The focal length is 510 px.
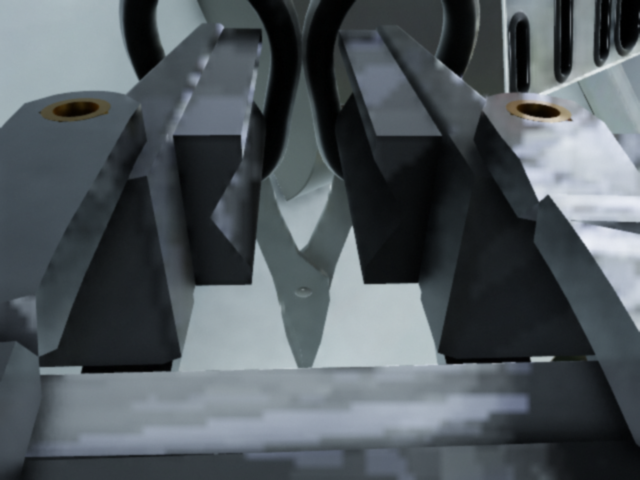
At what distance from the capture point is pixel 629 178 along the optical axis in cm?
4.0

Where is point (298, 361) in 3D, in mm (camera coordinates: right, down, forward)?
(-9, 52, 219)

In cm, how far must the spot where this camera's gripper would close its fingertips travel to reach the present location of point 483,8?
10.5

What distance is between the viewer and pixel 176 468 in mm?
23

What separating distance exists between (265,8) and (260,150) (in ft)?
0.082

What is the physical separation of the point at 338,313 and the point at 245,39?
26.7 cm

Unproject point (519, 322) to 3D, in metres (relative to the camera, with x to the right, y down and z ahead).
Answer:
(0.022, 0.009, 0.058)

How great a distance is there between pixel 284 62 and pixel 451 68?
0.109 feet

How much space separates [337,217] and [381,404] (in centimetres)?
11.9

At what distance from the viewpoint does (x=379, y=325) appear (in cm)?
35.9

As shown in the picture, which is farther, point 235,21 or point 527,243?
point 235,21

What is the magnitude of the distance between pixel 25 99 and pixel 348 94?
0.171 m

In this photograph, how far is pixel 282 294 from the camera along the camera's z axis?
0.564 ft

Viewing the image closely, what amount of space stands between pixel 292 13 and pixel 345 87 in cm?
15.8

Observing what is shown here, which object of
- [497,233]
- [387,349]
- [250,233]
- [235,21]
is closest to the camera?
[497,233]

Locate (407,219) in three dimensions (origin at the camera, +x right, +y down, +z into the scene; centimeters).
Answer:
(1.1, -0.3, 6.4)

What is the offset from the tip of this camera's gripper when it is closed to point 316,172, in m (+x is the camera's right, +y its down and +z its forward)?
(0.002, -0.008, 0.195)

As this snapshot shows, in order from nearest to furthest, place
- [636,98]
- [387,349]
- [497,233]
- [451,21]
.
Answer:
1. [497,233]
2. [451,21]
3. [387,349]
4. [636,98]

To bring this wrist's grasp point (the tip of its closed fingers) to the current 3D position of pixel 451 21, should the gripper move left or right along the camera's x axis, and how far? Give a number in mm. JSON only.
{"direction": "right", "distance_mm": 29}

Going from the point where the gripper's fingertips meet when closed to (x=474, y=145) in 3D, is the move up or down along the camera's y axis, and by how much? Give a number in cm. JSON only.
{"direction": "down", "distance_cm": 2.2}

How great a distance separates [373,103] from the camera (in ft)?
0.218

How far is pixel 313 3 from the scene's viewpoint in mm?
94

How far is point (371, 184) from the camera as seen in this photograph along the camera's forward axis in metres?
0.078

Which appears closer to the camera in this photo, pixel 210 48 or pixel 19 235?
pixel 19 235

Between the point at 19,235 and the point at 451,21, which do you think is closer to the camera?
the point at 19,235

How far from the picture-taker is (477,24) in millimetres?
98

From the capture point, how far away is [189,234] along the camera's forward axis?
6.4 cm
